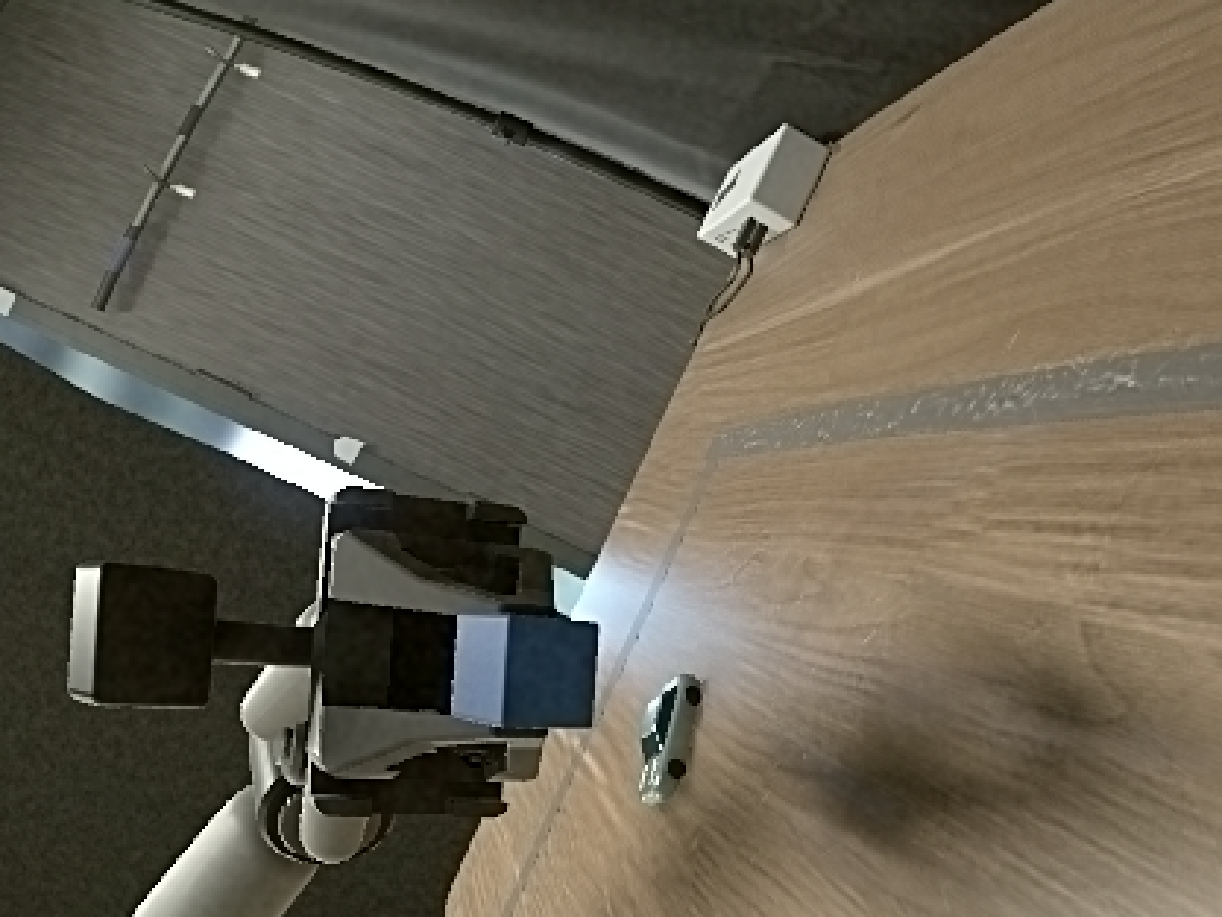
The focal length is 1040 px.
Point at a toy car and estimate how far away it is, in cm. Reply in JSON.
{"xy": [675, 701], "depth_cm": 53.7}
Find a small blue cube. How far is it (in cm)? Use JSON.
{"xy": [534, 660], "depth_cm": 23.2}
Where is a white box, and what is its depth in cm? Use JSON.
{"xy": [775, 177], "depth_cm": 75.1}
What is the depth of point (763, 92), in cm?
74.7
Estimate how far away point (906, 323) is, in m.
0.50
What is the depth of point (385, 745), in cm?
26.3
